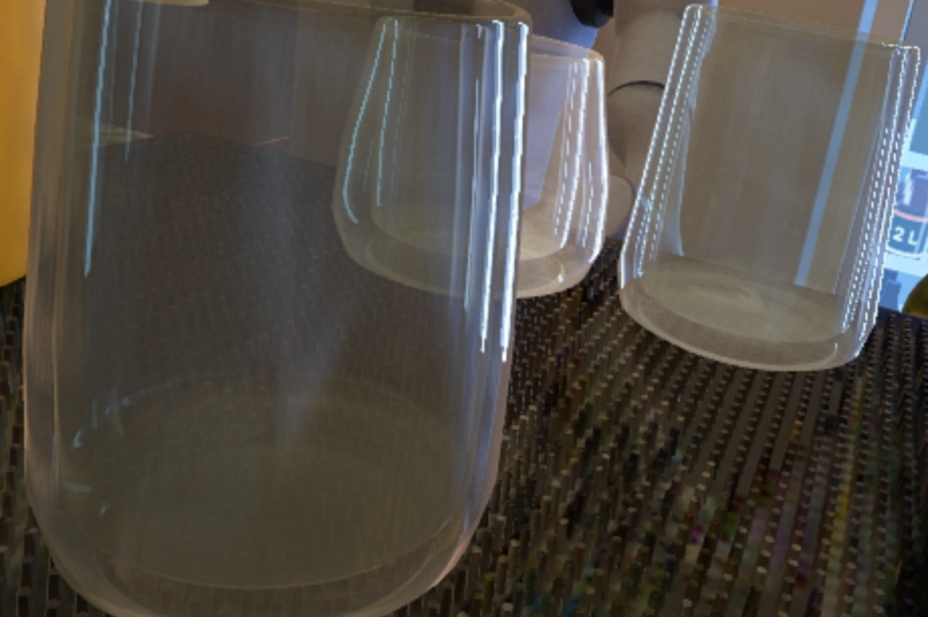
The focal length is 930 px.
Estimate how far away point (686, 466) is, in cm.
24.4
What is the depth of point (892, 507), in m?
0.25
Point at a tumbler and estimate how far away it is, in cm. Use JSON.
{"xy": [301, 115], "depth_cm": 12.5}
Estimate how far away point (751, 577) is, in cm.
21.1
